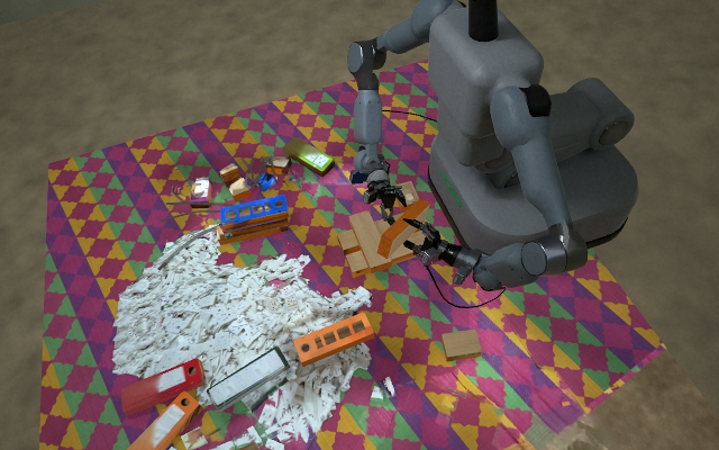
Question: how far between the long orange box @ [160, 437] and the long green-rimmed box @ [249, 371]
Give it in feet. Number only.
Answer: 1.0

Question: how far between the point at [490, 258] and the long wooden block @ [367, 228]
Give it in feet. Number only.
Answer: 1.8

Question: how far between the long red box @ [191, 372] and the lime green box @ [319, 167]
Give it in feet. Number only.
Answer: 3.0

Question: how far between the point at [473, 180] and the point at [492, 34]
Give it in feet. Number only.
Answer: 1.8

Question: how far between the point at [457, 56] and the point at [542, 186]
Give it in feet. Number only.
Answer: 1.3

Question: how far between the point at [342, 234] and the point at [320, 173]
Give it in feet. Number only.
Answer: 1.1

Question: Depth-wise, the long green-rimmed box @ [249, 371] or the point at [342, 234]: which comes first?
Answer: long green-rimmed box @ [249, 371]

Question: What is the distance between the camera and the lime green box @ [319, 167]? Give it in feet. Number only.
Answer: 6.8

